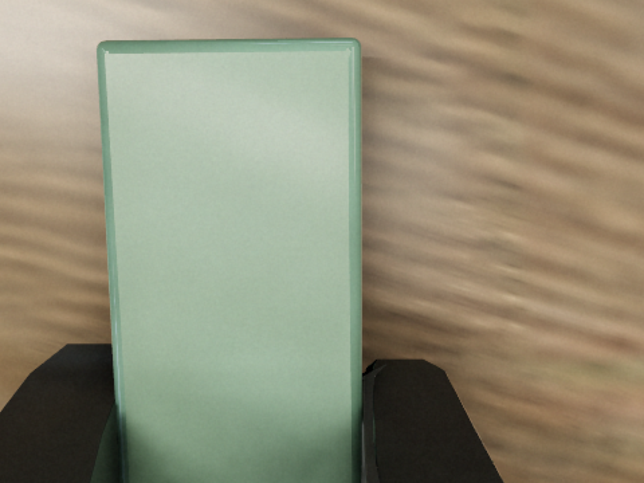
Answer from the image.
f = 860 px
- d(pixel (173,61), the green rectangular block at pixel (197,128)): 0.8 centimeters
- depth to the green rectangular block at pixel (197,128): 9.7 centimeters
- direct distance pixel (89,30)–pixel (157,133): 4.1 centimeters
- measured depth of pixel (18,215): 13.4 centimeters
